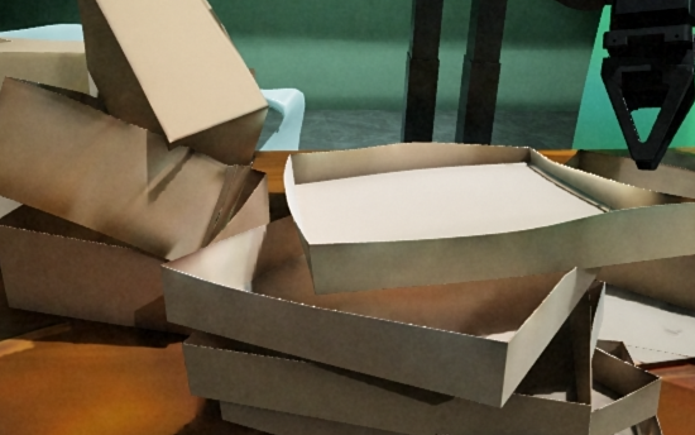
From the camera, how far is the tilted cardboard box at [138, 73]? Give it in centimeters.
37.1 cm from the camera.
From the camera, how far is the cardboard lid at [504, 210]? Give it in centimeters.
28.3 cm from the camera.
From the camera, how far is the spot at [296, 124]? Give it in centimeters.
143.4 cm from the camera.
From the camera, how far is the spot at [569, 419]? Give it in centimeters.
20.6 cm from the camera.
